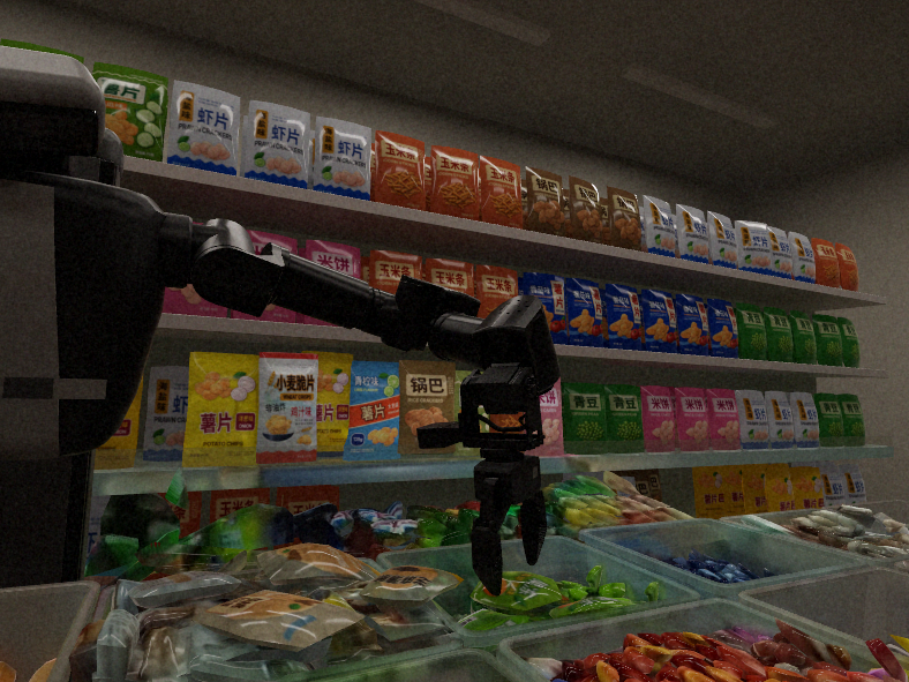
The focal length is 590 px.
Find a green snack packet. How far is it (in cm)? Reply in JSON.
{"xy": [526, 594], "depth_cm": 71.9}
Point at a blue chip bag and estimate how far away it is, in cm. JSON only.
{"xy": [382, 411], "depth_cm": 159.6}
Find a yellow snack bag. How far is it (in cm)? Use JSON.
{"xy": [220, 396], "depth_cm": 141.0}
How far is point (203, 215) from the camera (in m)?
1.675
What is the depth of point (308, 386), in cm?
149.3
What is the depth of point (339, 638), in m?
0.522
